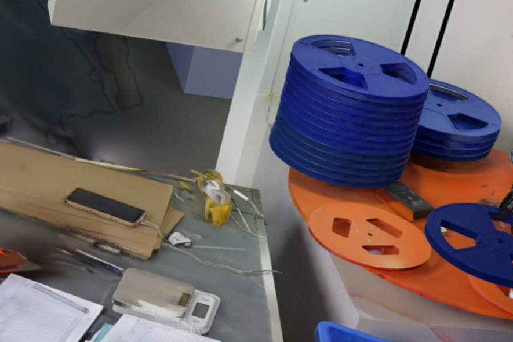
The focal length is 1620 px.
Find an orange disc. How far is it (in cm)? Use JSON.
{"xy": [361, 250], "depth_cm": 349.8}
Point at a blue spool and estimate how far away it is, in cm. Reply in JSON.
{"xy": [326, 62], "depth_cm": 373.4}
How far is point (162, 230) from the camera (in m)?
3.520
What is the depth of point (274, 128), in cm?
383.4
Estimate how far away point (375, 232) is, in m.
3.584
